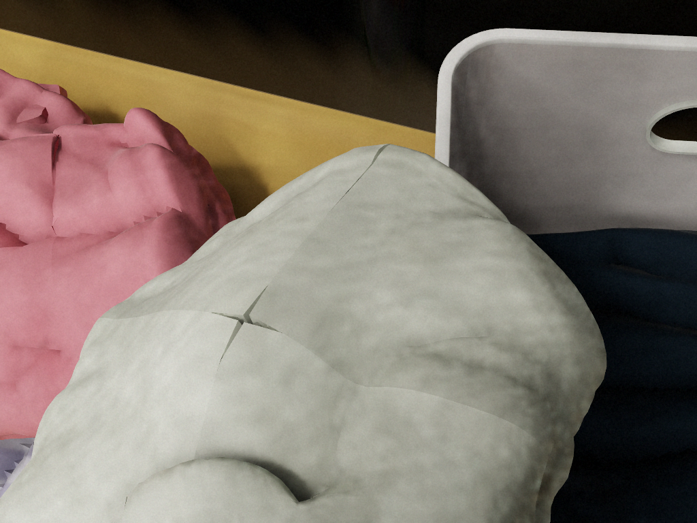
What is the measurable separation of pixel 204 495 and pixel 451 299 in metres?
0.065

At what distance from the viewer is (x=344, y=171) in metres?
0.207

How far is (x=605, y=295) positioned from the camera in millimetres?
379

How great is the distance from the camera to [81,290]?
1.054 feet

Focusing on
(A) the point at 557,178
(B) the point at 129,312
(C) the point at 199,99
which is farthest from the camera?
(C) the point at 199,99

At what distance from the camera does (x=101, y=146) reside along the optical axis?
38.3cm

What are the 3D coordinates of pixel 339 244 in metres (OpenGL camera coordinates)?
(-0.002, 0.004, -0.185)

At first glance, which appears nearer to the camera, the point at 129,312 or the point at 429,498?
the point at 429,498

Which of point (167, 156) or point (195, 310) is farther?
point (167, 156)

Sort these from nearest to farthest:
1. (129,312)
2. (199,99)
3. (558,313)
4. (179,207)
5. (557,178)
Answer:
(558,313)
(129,312)
(179,207)
(557,178)
(199,99)

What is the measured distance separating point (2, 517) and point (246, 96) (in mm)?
349

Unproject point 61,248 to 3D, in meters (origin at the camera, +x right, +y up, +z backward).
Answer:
(-0.118, 0.005, -0.338)

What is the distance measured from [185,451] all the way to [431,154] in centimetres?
33.6

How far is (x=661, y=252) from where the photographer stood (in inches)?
15.37

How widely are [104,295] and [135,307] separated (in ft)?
0.388

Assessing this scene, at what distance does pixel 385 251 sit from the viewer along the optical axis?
0.609ft

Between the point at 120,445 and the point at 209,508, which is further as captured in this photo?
the point at 120,445

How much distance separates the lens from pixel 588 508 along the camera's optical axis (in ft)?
1.009

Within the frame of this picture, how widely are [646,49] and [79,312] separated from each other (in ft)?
0.782

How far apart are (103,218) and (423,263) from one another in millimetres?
203

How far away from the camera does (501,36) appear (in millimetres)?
310

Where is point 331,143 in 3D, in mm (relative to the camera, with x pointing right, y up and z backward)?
(-10, 69, -479)

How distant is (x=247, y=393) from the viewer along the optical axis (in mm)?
164
